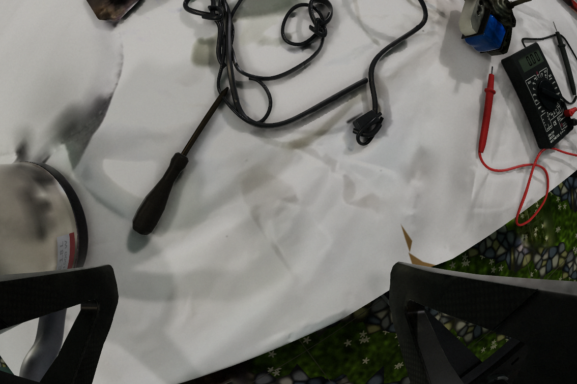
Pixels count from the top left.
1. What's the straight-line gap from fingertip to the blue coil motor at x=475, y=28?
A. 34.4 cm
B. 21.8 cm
A.
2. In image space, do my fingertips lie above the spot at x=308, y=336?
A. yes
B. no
A.
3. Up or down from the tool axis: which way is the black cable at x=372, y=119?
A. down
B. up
B.
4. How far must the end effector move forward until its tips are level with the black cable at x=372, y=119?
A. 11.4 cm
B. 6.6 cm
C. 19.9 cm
C.
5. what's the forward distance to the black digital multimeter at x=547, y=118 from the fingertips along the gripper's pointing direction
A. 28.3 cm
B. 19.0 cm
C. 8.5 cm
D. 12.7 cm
B.
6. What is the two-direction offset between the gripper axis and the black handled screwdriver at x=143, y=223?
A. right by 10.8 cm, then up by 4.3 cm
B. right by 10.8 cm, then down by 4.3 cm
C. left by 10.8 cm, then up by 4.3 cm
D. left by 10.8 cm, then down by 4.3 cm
D.
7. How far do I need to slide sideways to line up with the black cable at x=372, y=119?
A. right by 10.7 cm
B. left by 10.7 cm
A.
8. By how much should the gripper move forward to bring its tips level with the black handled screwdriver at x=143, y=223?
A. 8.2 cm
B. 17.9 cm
B.
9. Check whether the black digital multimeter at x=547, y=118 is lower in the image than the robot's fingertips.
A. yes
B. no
B.
